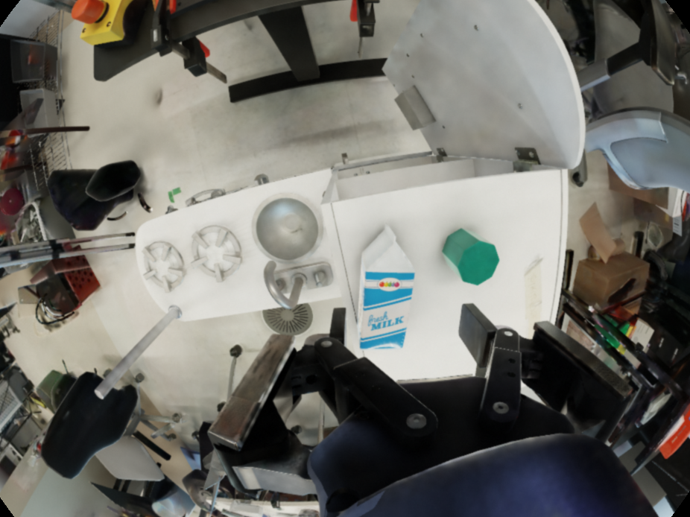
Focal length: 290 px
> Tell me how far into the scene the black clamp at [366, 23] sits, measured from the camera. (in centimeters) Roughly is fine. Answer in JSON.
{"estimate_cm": 29}
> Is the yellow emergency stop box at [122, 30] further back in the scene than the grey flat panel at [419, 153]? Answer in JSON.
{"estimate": false}
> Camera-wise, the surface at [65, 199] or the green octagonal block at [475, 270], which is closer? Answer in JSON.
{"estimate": "green octagonal block at [475, 270]"}
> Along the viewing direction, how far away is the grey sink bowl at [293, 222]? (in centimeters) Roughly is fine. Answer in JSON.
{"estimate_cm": 70}
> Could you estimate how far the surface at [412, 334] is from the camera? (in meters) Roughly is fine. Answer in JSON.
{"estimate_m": 0.29}
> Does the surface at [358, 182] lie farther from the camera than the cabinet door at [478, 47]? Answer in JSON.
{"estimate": true}
